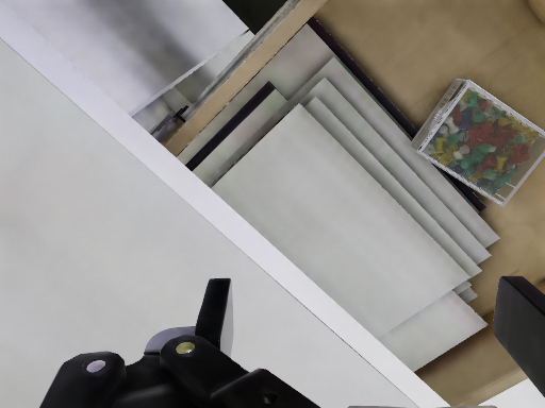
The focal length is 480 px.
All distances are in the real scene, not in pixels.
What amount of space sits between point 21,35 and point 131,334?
208 mm

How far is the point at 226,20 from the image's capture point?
857mm

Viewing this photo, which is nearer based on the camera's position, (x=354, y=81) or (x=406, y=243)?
(x=354, y=81)

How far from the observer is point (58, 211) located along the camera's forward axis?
306 millimetres

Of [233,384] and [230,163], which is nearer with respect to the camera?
[233,384]

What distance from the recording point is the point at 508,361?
43.4 centimetres

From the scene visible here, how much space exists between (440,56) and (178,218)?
0.828 feet

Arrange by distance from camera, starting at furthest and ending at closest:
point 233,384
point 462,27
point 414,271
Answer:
point 414,271 > point 462,27 > point 233,384

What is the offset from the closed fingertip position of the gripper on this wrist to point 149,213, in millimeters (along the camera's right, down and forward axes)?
(-107, -23, 131)

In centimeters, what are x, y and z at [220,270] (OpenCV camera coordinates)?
(-3.4, 4.4, 31.3)

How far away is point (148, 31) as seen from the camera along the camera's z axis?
1.715ft

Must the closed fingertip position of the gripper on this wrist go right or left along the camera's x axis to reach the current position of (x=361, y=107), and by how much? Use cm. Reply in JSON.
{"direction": "right", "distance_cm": 4.5}

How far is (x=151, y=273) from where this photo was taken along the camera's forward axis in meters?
0.319

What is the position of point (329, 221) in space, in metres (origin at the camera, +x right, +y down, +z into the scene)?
(0.052, 0.016, 0.432)

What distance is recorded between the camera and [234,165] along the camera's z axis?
416 mm

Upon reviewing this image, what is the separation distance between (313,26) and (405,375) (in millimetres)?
283

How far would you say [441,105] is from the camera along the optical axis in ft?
1.286

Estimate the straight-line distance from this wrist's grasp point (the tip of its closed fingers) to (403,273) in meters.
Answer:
0.298

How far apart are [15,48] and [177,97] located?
8.59 inches

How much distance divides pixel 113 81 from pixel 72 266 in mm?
155

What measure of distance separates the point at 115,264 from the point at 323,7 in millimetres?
253

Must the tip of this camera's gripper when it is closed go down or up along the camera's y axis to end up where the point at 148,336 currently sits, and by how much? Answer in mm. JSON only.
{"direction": "down", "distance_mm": 67}

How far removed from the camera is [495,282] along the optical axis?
477mm

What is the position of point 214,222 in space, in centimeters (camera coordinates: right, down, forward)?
(-3.7, 1.2, 30.4)

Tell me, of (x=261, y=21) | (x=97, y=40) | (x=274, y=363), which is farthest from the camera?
(x=261, y=21)

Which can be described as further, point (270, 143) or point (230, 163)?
point (230, 163)

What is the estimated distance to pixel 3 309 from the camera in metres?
0.346
